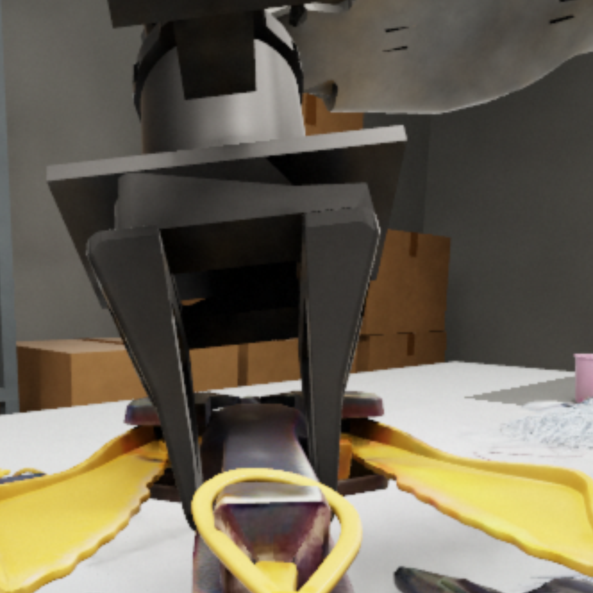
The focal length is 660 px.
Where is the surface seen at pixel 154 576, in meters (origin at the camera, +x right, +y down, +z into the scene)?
(-0.086, 0.170, 0.373)

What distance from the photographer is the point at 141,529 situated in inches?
17.76

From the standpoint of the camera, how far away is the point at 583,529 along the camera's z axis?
14.9cm

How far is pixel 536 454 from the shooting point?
746 mm

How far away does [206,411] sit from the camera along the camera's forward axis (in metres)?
0.225

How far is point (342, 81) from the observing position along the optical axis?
0.960 ft

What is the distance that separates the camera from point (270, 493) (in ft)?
0.427

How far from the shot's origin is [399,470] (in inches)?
7.85

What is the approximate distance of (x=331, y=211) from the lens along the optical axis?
0.185 m

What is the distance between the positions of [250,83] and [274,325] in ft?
0.250

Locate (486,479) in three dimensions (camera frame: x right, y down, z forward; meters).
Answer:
(0.054, 0.054, 0.191)

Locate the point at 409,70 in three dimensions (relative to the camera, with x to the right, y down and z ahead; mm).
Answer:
(44, -89, 302)

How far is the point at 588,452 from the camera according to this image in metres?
0.765

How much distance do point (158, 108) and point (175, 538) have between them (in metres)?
0.314
